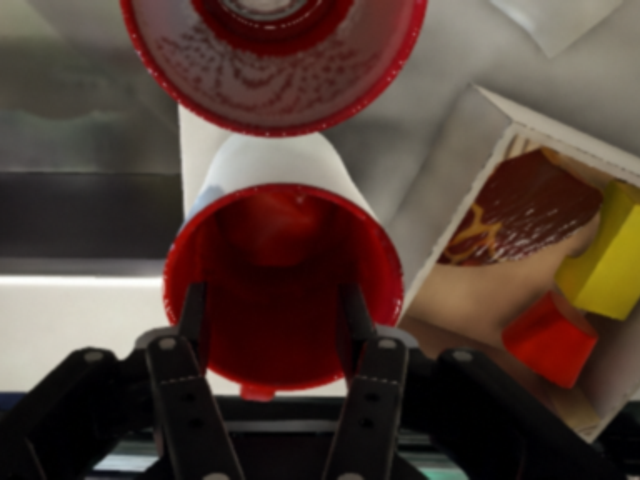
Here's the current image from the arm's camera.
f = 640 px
Can you see if the red block at pixel 549,344 is left of the fingertips? True or false?
Answer: False
Hey, is the hand aimed at point 255,55 to within about 4.5 cm? True or false?
Answer: False
what sideways move puts the gripper in line with the yellow block at pixel 615,257?
Answer: Right by 16.8 cm
Looking at the wrist camera feed, what's the up/down separation between the red block at pixel 549,344 and the gripper's pointing line?
Answer: Down by 6.9 cm
In the direction the gripper is pointing, how far off is the red block at pixel 549,344?
Answer: 8.6 cm
tcp to the yellow block at pixel 615,257 along the approach axis, how far
Answer: 9.2 cm
